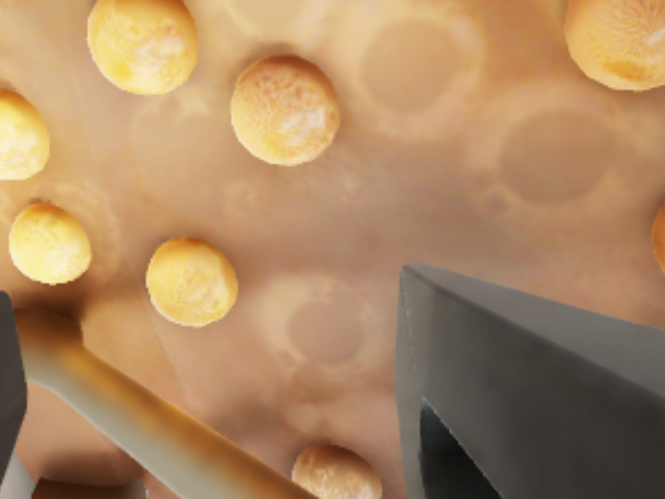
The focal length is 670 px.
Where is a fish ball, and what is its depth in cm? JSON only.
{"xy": [281, 93], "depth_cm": 14.7}
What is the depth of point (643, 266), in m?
0.147
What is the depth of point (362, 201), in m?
0.163
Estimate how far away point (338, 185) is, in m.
0.164
